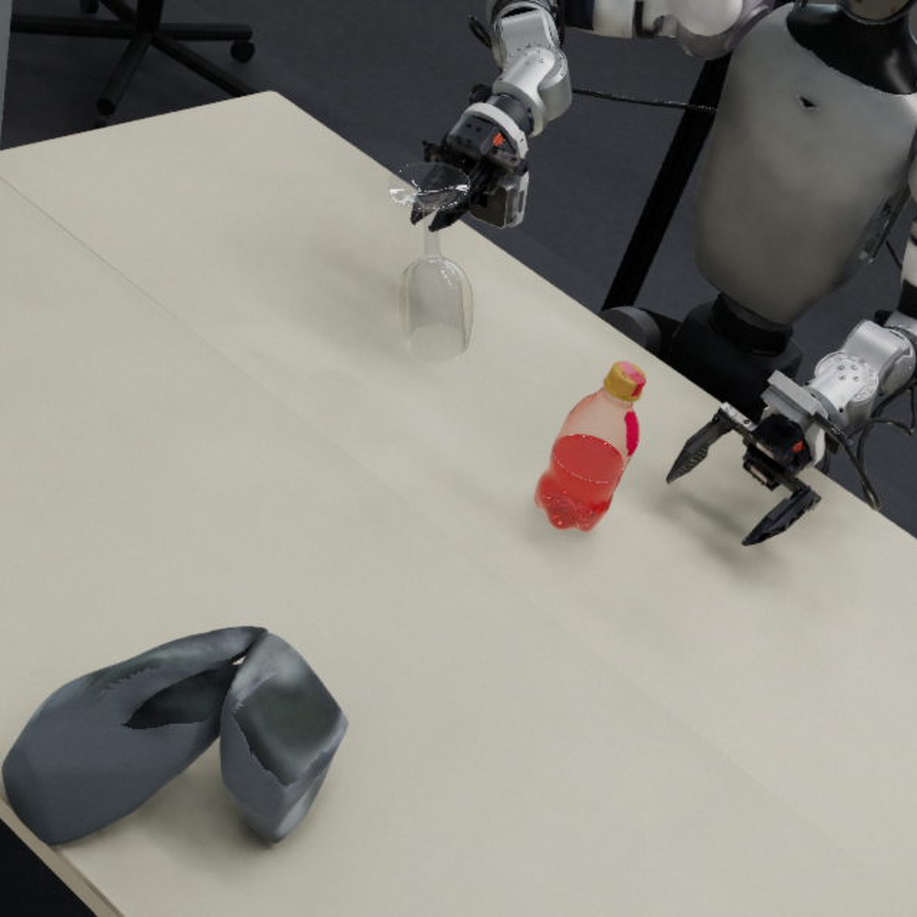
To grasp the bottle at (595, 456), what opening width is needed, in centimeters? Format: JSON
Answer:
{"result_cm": 6.1}
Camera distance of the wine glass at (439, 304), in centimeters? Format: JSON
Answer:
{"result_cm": 120.6}
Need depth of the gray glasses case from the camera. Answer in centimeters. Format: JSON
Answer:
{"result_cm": 77.9}
